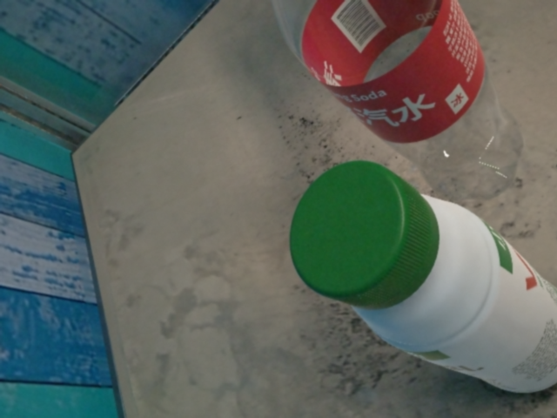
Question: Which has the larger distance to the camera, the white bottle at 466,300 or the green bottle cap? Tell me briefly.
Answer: Farther: the white bottle

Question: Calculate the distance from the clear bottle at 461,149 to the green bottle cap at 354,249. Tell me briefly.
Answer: roughly 15.2 cm

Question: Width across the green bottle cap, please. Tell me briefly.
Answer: Approximately 4.1 cm.

